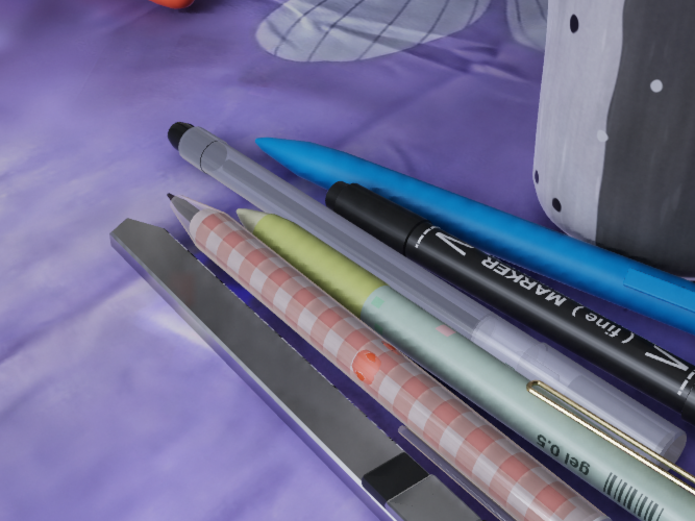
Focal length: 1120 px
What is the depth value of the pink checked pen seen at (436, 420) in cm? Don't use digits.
Twenty centimetres
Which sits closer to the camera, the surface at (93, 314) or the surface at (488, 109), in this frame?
The surface at (93, 314)
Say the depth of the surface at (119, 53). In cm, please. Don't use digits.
Thirty-three centimetres
